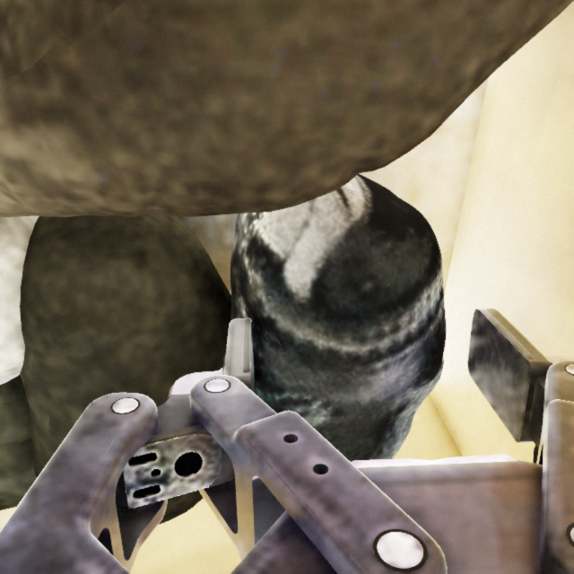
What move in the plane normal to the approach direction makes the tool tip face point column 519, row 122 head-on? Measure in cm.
Right by 5.1 cm, up by 6.2 cm
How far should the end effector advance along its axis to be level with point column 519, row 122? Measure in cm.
Around 2.0 cm
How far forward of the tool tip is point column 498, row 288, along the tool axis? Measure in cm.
Around 4.4 cm
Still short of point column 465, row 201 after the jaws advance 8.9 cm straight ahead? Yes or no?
No
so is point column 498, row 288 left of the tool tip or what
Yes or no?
No
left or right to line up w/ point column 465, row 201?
Right
